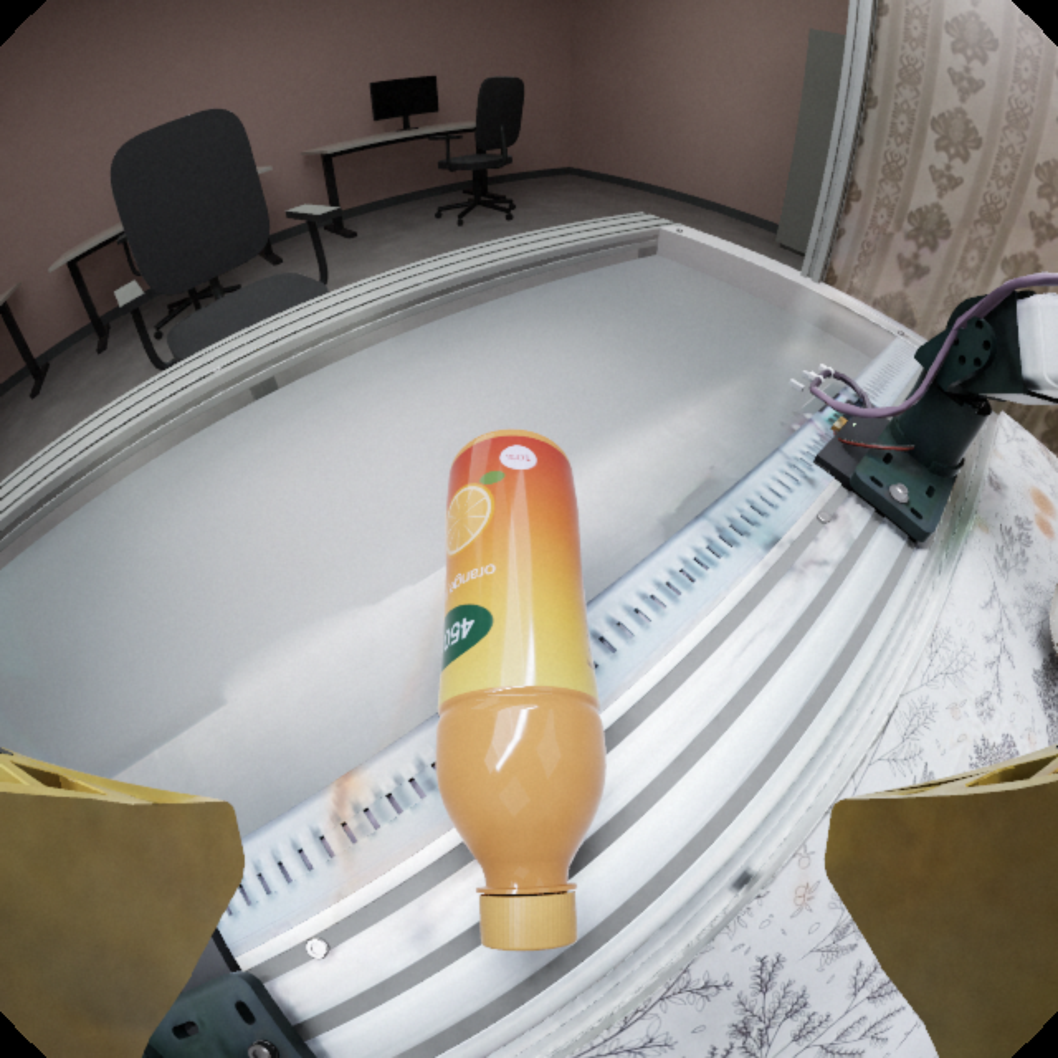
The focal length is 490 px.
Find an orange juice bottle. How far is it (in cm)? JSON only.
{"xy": [539, 675], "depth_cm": 15.0}
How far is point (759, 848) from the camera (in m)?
0.17
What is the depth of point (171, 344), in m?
1.08
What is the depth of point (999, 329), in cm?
17.9
